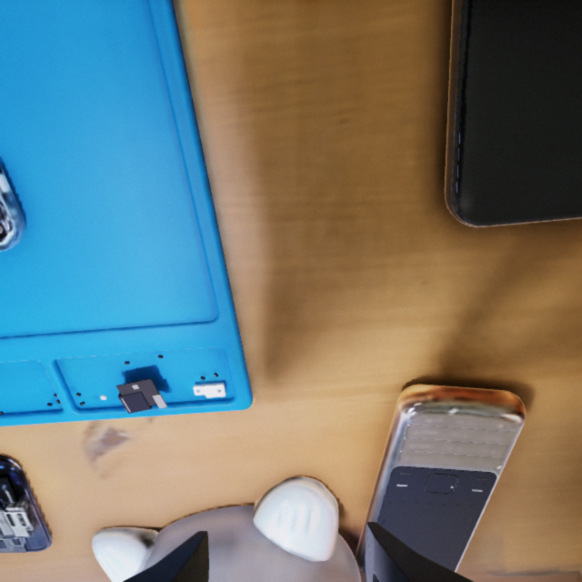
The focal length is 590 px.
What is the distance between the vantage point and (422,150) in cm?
16.1

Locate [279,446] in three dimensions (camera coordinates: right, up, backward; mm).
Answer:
(-4, -61, -231)

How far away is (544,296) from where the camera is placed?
18.8cm

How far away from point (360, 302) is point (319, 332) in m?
0.018

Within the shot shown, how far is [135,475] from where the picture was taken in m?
0.242

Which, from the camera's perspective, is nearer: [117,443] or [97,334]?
[97,334]

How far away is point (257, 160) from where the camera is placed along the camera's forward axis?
163 millimetres

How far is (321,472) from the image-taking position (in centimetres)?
23.9

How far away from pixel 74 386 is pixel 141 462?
4.6cm

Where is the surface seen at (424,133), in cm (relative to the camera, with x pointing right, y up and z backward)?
(3.5, 4.2, -15.8)

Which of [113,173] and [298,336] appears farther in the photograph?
[298,336]

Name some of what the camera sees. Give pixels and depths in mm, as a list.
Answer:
- small white bracket (210, 393): 209 mm

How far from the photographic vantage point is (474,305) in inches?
7.49

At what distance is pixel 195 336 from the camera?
19.5cm

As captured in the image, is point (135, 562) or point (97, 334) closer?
point (97, 334)

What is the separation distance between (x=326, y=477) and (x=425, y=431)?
0.178 feet

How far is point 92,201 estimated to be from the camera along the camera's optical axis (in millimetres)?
168

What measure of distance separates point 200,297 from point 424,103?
3.44 inches
